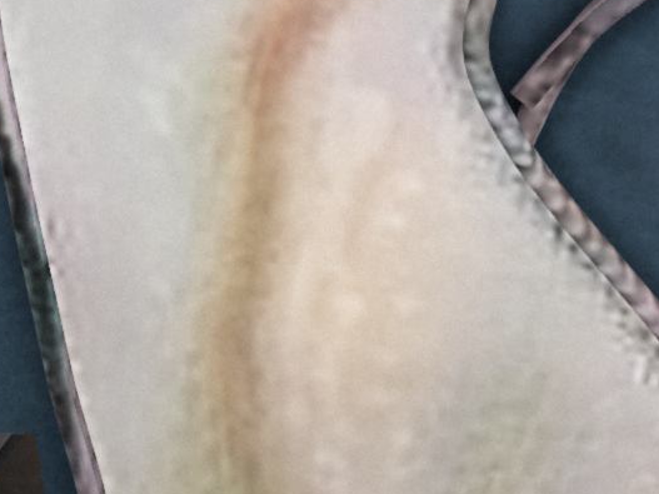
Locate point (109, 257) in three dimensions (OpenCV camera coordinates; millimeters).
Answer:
(-42, 2, 228)

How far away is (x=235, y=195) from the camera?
0.760ft

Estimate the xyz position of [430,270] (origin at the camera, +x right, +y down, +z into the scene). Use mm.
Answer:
(19, 5, 228)

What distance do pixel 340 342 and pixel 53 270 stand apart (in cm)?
5.7

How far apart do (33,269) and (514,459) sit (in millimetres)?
100

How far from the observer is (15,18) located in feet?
0.75

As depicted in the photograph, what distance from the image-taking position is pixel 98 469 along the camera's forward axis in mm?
221

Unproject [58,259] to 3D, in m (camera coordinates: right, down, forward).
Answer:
(-0.052, 0.002, 0.227)

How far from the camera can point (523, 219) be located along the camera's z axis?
9.00 inches

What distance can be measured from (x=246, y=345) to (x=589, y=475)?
0.237 feet

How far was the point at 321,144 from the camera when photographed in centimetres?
22.5

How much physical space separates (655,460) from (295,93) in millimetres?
101

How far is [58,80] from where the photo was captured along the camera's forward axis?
0.750 feet

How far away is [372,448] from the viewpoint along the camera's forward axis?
22.8 centimetres

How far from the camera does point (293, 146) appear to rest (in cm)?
22.7

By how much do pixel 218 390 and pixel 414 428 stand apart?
0.127 feet

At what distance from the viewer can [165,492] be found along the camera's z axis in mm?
224

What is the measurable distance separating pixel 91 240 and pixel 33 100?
1.16 inches
